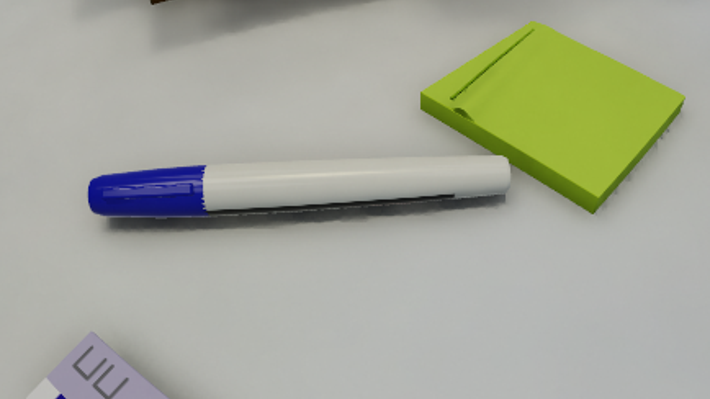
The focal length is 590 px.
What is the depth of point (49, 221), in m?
0.182
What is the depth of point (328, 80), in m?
0.236
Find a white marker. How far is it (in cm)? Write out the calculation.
Location: (375, 174)
Endpoints: (203, 190), (510, 176)
Apparent span = √((510 - 203)² + (190 - 176)²) = 307 px
True span ≈ 9.5 cm
Distance from the camera = focal length · true span / apparent span = 590 · 9.5 / 307 = 18.3 cm
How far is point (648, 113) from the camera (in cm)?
20.7
